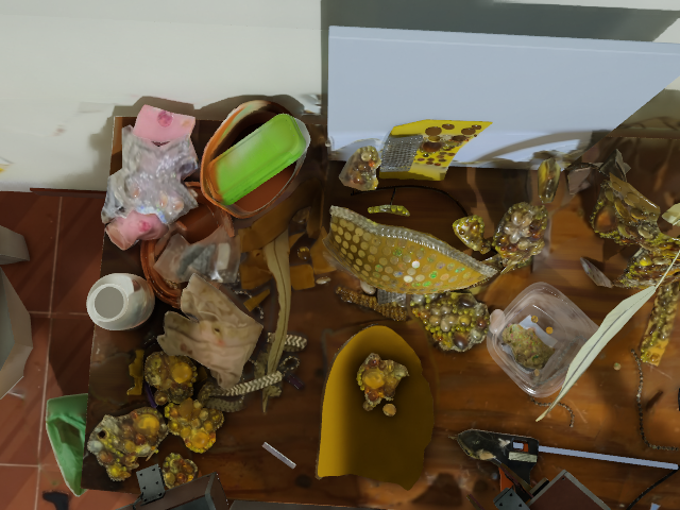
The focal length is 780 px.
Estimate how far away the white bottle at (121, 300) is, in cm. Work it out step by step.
True span ≈ 7.4 cm
Opposite edges: (121, 273), (121, 330)
Span in the image = 330 - 273 = 57 px
Depth = focal length * true span / span in the image = 780 * 7.4 / 57 = 101.3 cm
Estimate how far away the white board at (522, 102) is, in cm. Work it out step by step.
True span ≈ 33.9 cm
Opposite edges: (328, 92), (638, 108)
Span in the image = sqrt((638 - 328)^2 + (108 - 92)^2) = 310 px
Depth = focal length * true span / span in the image = 780 * 33.9 / 310 = 85.3 cm
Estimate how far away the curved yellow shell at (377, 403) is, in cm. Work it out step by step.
True span ≈ 21.1 cm
Opposite edges: (369, 477), (387, 327)
Span in the image = sqrt((387 - 369)^2 + (477 - 327)^2) = 151 px
Depth = focal length * true span / span in the image = 780 * 21.1 / 151 = 109.0 cm
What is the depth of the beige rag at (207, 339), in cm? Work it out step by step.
True span ≈ 9.2 cm
Opposite edges: (194, 359), (233, 302)
Span in the image = sqrt((233 - 194)^2 + (359 - 302)^2) = 69 px
Depth = focal length * true span / span in the image = 780 * 9.2 / 69 = 104.0 cm
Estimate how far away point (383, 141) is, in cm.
102.3
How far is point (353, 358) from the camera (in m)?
1.07
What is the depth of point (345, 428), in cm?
106.8
